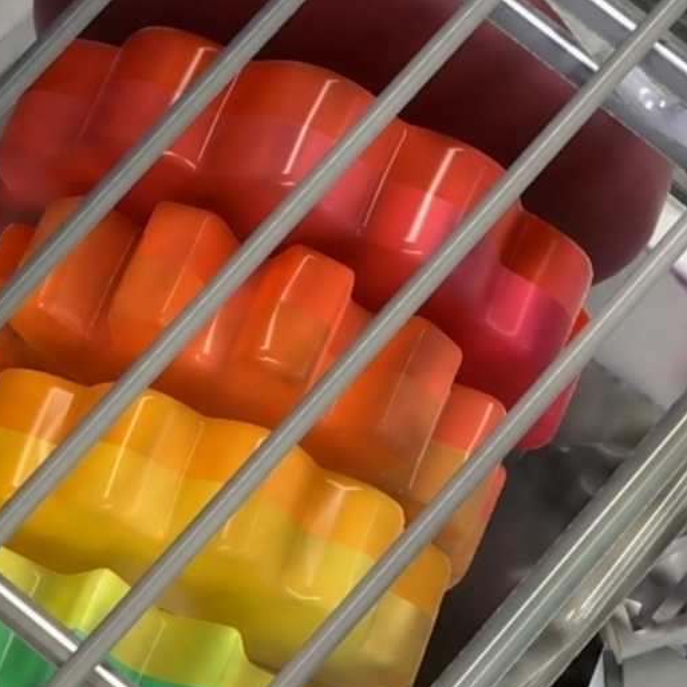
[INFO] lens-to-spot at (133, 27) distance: 1046 mm
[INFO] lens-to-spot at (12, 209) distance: 1042 mm
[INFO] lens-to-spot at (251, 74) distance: 991 mm
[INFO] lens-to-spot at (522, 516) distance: 1122 mm
